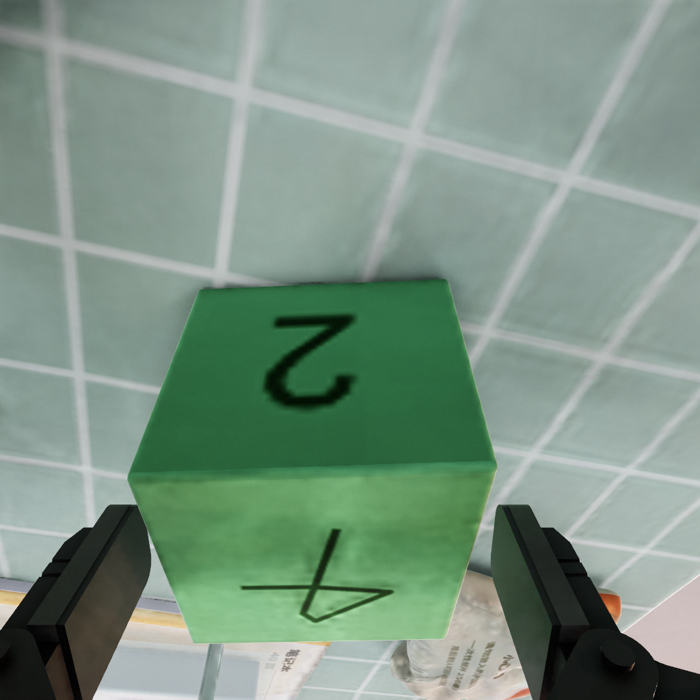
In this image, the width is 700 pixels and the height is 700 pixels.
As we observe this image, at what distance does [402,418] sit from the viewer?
0.348 feet

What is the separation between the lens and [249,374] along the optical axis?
118 millimetres

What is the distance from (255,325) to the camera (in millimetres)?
132

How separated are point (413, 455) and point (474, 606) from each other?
0.157 m

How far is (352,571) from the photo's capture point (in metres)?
0.119

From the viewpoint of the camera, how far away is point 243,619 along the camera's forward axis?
5.24 inches

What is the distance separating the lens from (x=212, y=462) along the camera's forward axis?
100 millimetres

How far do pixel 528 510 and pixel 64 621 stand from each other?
9.6cm

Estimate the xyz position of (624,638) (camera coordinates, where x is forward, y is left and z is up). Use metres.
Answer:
(0.091, -0.046, -0.048)

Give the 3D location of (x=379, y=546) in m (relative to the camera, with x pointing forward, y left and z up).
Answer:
(0.112, -0.006, -0.041)

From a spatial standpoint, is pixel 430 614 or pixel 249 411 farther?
pixel 430 614

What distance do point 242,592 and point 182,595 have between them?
14 mm

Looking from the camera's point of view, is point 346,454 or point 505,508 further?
point 505,508

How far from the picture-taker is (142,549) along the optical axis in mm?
130

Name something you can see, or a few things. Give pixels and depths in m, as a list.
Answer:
- green cube (321,412): 0.108 m

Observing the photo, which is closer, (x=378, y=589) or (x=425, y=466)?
(x=425, y=466)

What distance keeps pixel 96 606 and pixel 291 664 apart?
22.7 cm

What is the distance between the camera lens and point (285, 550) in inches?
4.45
